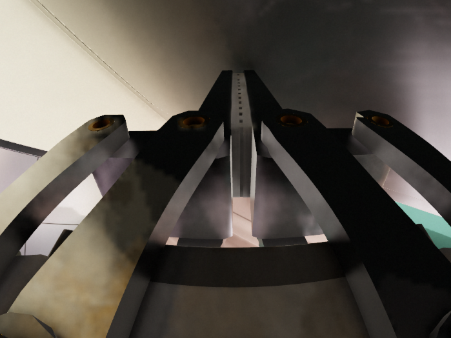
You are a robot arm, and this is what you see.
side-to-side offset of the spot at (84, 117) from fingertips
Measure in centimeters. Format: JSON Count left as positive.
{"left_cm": 17.4}
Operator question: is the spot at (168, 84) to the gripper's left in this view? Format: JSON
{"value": true}
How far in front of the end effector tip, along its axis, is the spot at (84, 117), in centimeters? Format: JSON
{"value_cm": 11.3}
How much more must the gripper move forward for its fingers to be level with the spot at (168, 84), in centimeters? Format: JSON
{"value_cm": 6.7}
